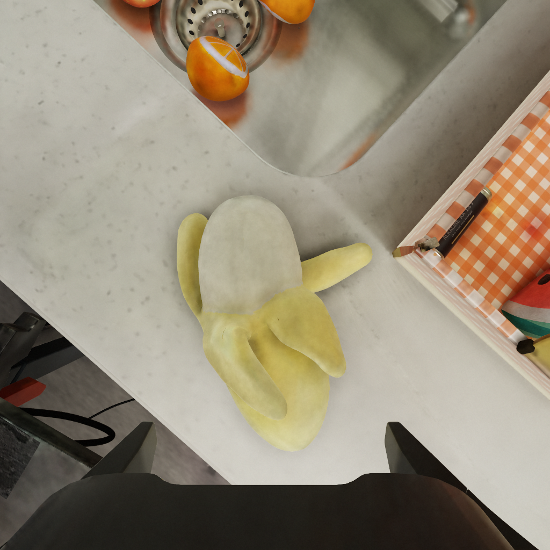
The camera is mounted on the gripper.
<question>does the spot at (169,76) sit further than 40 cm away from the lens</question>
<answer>nope</answer>
